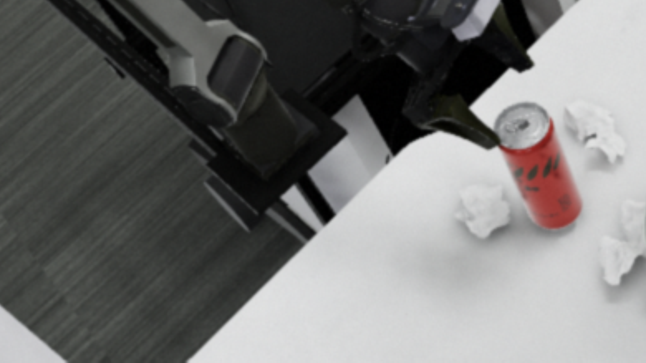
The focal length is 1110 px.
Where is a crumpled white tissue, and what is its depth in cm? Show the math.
Pixel: (479, 208)
Opposite edges: (460, 220), (501, 199)
Size in the image = √((501 - 460)² + (220 - 199)²) = 46 px
Real size ≈ 4.9 cm
Depth = focal length × real size / size in the image = 1110 × 4.9 / 46 = 118.2 cm
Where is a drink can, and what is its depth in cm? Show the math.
Pixel: (542, 178)
Opposite edges: (512, 176), (566, 155)
Size in the image = √((566 - 512)² + (176 - 155)²) = 58 px
Real size ≈ 5.5 cm
Depth = focal length × real size / size in the image = 1110 × 5.5 / 58 = 105.3 cm
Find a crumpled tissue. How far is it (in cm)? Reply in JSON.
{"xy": [612, 257], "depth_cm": 104.8}
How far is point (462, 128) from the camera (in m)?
0.988
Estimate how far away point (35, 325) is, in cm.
233.5
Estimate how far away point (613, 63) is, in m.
1.234
